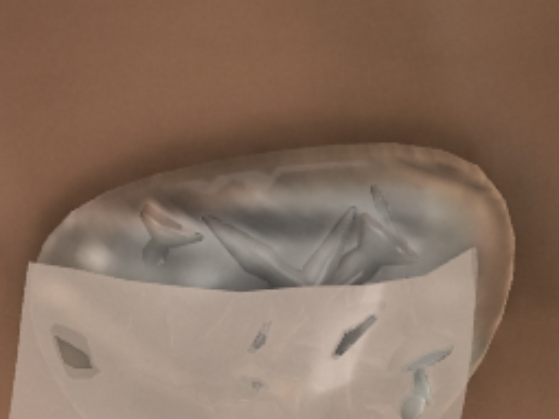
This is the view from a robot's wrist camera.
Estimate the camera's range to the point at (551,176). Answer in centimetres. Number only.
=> 8.4
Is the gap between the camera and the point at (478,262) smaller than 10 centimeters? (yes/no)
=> yes
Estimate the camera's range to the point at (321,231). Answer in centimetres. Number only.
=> 7.5
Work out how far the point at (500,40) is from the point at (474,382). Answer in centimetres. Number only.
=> 3.5
